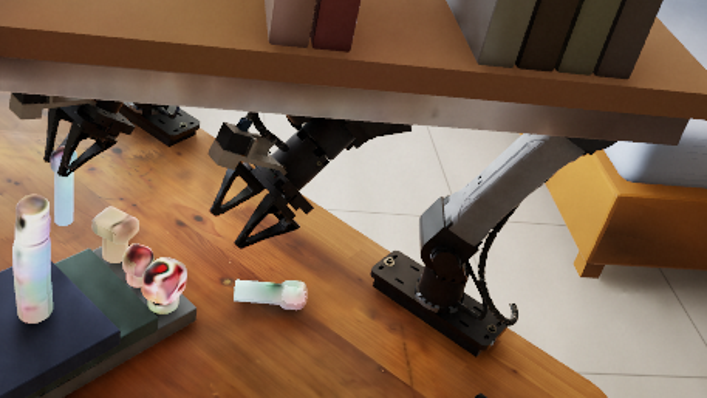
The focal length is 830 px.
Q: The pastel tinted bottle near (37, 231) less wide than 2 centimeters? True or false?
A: false
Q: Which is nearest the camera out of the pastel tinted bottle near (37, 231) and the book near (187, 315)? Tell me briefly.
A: Should be the pastel tinted bottle.
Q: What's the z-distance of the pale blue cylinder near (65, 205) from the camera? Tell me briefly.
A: 106.1 centimeters, roughly.
